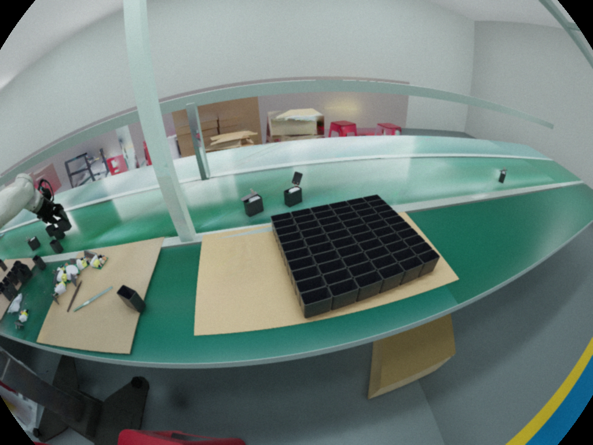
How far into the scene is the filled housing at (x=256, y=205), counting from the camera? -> Approx. 71.8 cm.
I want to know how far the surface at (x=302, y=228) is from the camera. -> Approx. 60.3 cm.
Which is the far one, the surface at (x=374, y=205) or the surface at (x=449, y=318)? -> The surface at (x=449, y=318).
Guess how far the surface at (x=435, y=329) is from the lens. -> Approx. 86.3 cm.
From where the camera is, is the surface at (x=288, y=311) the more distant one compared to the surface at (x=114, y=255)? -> No.
